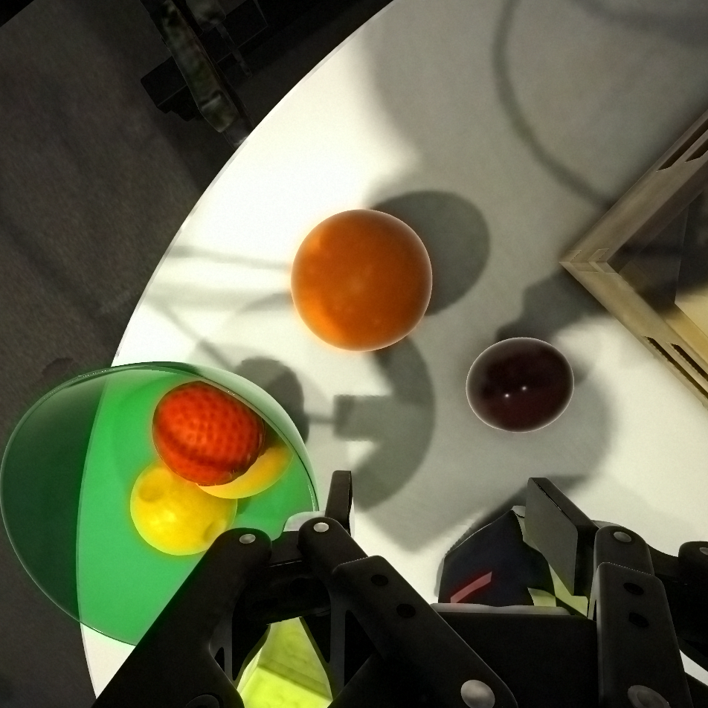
[request] how far away is the red strawberry at (235,434) from the camera in this shot
Report lengths in m. Leave out the unit.
[reply] 0.177
[request] Report the depth value at the orange fruit at (389,272). Report lengths in m. Leave out the unit.
[reply] 0.180
[request] How far apart are point (156,103) and the dark plum at (509,387) in real space, point to point, in m? Leave out the unit.
[reply] 0.899
[request] Identify the one closer to the camera: point (388,431) or point (624,621).
[reply] point (624,621)
[request] If I'm looking through this camera, how far away is the dark plum at (509,387), in m? Leave out the unit.
[reply] 0.210
